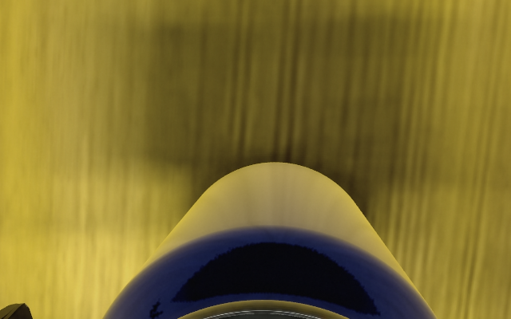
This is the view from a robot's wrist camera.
required lateral move for point (136, 6) ... left
measured fingertip distance to point (343, 84) (cm) ... 10.3
Hand cam up/down from the tool axis for point (34, 96) ... up
point (34, 96) sideways correction (cm; positive means right) ... -8.2
forward end effector travel left to point (34, 96) (cm) ... 9.7
up-down alignment to point (136, 6), tool frame (cm; count down as positive) ... -3.9
